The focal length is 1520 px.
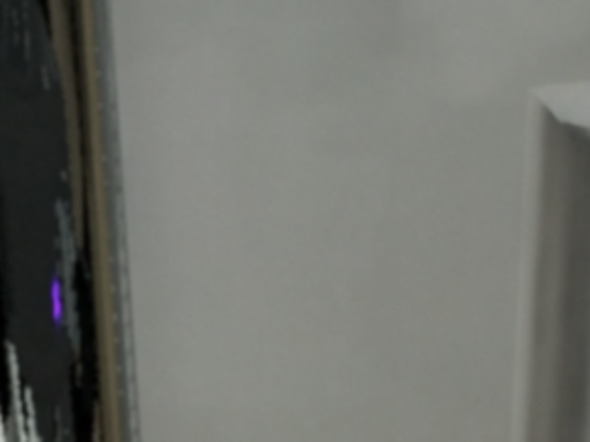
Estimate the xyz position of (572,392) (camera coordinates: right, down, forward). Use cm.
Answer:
(4.5, 2.8, 25.7)

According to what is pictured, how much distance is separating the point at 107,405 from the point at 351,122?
3.20 inches

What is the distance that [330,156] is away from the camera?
0.709 ft

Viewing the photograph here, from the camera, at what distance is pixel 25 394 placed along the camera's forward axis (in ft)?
0.46

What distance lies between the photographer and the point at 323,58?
0.690 ft

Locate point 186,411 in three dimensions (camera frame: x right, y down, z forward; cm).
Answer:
(-1.6, 2.8, 22.3)

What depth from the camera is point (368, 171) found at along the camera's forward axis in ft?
0.72

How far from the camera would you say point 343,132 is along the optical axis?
0.21m

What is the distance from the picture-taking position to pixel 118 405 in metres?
0.15

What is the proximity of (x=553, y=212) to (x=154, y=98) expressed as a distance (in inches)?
2.67

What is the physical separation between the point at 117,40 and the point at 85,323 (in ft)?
0.22

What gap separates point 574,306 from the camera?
25.1 centimetres

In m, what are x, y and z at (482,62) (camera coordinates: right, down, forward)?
(0.027, -0.023, 0.219)

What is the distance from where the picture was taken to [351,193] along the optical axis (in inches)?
8.63

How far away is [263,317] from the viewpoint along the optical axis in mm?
222
